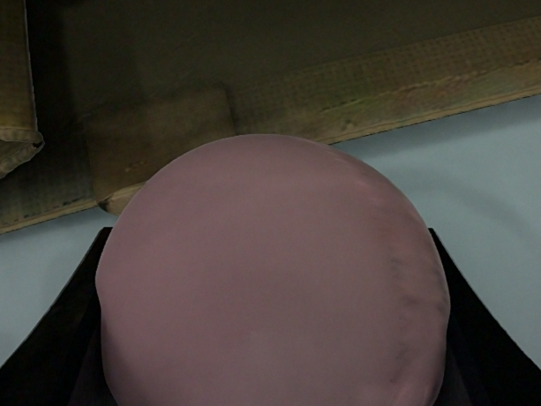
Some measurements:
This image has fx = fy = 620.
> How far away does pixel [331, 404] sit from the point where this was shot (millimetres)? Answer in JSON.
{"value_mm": 104}
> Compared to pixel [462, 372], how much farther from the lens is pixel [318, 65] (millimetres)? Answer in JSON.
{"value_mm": 86}
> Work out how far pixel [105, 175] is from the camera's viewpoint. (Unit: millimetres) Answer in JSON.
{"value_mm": 178}
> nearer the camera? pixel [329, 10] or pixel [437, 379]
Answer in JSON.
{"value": "pixel [437, 379]"}
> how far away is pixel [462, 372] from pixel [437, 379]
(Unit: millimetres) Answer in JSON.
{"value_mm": 8}
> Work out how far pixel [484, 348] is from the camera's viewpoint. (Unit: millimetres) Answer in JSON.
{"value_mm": 106}
